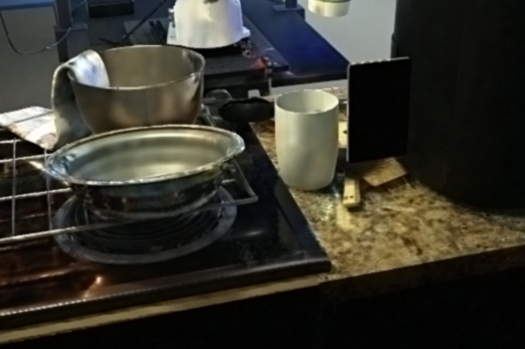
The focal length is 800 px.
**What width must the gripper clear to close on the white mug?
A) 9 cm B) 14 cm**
A

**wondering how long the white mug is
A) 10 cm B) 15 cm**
B

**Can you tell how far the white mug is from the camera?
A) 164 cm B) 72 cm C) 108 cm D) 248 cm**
C

